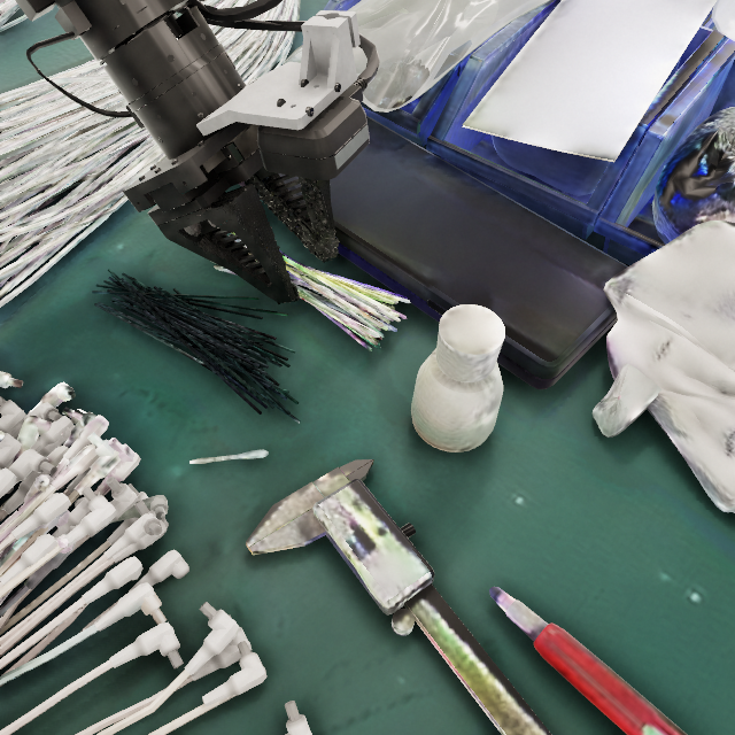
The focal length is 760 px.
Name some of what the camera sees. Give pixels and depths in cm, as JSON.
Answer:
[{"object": "small white bottle", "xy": [456, 408], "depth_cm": 36.8}, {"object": "white sheet", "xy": [610, 71], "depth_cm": 48.9}]

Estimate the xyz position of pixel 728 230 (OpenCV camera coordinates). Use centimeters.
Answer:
(19.2, -7.3, 40.4)

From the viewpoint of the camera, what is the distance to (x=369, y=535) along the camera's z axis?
0.352m

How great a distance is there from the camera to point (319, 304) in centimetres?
43.5

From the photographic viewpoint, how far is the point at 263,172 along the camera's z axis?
1.471ft

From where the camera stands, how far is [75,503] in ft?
1.216

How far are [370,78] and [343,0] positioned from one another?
219 millimetres

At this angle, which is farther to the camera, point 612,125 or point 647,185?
point 647,185

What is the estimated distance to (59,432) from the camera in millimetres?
384

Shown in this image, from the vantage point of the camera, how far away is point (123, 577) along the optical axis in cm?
33.5

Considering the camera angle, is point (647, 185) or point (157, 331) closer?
point (157, 331)

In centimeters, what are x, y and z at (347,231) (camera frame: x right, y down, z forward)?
(-1.2, -8.4, 46.9)

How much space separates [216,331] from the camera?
437 mm

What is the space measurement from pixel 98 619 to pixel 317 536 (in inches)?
4.03

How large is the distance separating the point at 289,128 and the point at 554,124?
0.684 ft

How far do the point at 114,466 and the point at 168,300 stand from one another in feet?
0.391

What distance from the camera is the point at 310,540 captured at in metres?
0.359

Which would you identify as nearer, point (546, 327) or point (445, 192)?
point (546, 327)
